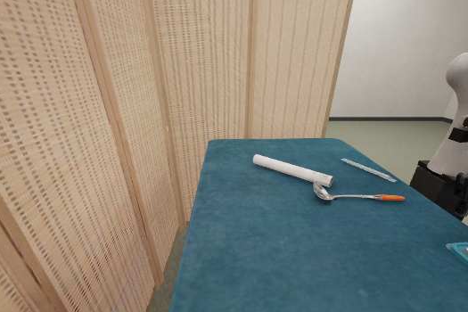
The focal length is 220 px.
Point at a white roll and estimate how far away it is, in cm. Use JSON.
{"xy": [311, 175], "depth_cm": 75.4}
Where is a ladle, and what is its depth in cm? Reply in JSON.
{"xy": [322, 195], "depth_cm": 64.5}
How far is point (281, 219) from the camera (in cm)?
58.9
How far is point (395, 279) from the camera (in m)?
0.430
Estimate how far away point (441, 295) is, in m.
0.401
